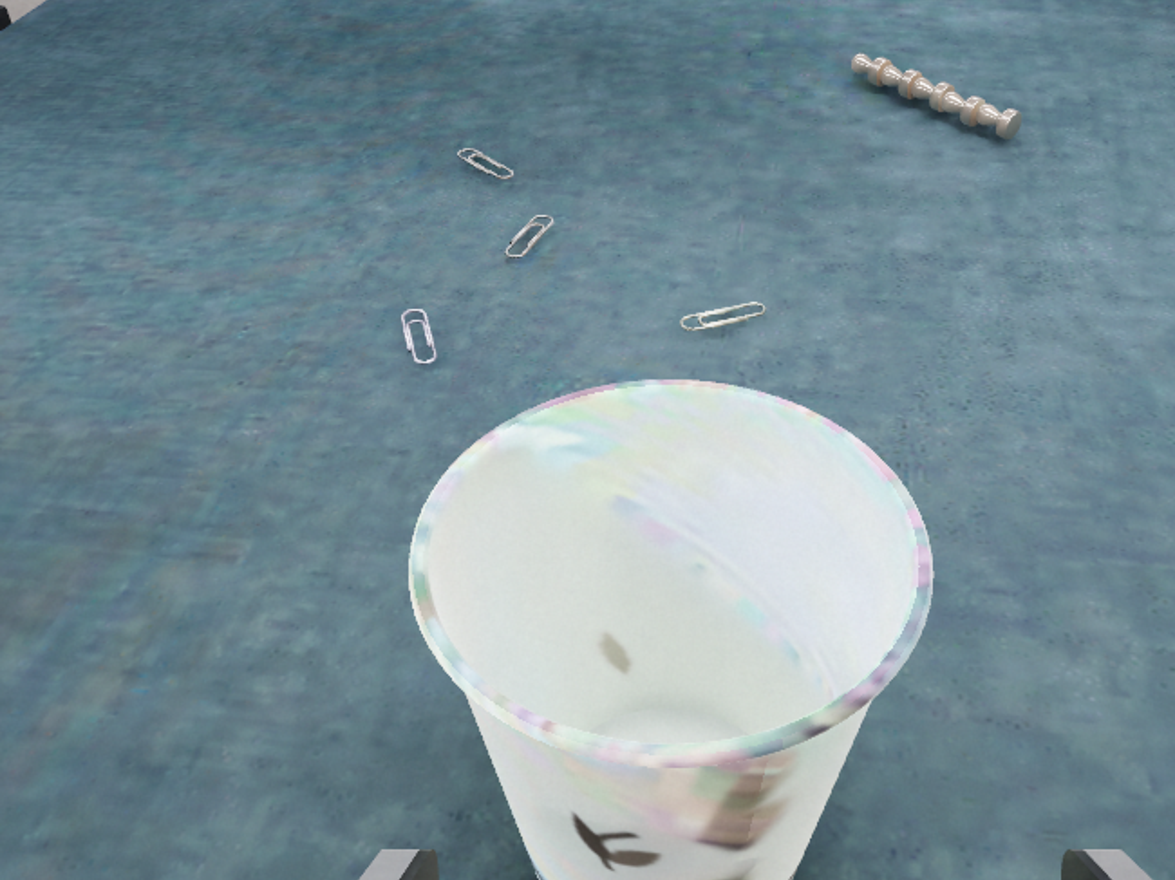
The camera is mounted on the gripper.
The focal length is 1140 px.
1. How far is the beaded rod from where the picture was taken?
The depth is 46.8 cm.
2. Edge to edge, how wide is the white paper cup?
Probably around 7.2 cm.
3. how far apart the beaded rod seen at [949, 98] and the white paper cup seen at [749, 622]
That's roughly 31.8 cm.
